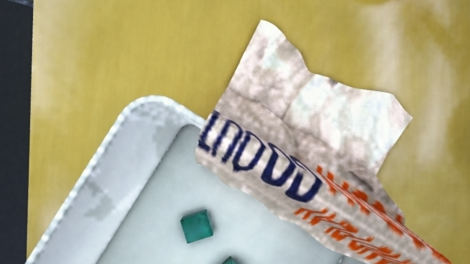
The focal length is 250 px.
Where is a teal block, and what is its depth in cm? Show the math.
Location: (200, 222)
Endpoints: (183, 230), (210, 221)
Apparent size = √((210 - 183)² + (230 - 221)²) = 28 px
Actual size ≈ 3.5 cm
Distance = focal length × actual size / apparent size = 250 × 3.5 / 28 = 31.2 cm
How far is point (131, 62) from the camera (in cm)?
33.6
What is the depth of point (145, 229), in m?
0.325
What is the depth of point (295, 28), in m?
0.333
